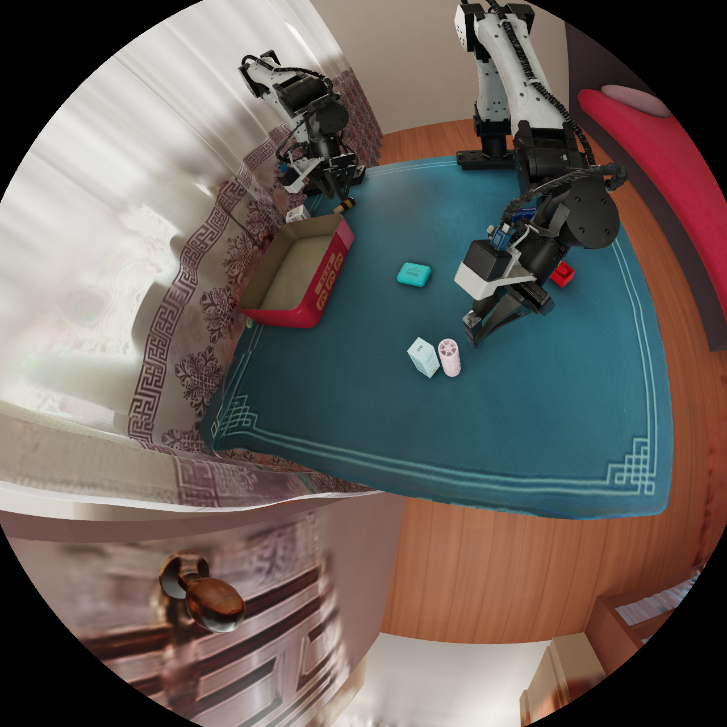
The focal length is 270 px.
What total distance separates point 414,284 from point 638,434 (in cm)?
42.3

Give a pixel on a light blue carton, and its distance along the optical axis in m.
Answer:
(426, 363), 0.340 m

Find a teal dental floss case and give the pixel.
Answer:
[409, 270]

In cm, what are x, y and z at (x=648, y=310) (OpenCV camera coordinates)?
(46.2, -8.5, 26.4)

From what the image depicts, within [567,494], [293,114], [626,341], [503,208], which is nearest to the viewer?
[567,494]

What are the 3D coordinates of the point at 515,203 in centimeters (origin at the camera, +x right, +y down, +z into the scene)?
(11.8, -12.4, 16.4)

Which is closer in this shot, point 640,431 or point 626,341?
point 640,431

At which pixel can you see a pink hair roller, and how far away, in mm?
(448, 349), 314 mm

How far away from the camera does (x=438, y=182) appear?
542 millimetres

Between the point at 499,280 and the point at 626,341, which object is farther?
the point at 626,341

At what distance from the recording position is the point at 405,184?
1.904ft

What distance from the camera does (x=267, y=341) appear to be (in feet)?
1.754

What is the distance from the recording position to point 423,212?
516mm

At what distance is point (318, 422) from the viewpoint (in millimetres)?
419

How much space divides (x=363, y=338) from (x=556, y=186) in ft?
1.180

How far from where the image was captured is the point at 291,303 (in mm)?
549

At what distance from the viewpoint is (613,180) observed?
4.51 inches

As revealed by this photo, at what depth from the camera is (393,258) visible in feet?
1.621

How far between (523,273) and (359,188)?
59.2cm

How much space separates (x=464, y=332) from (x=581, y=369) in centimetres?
18.5
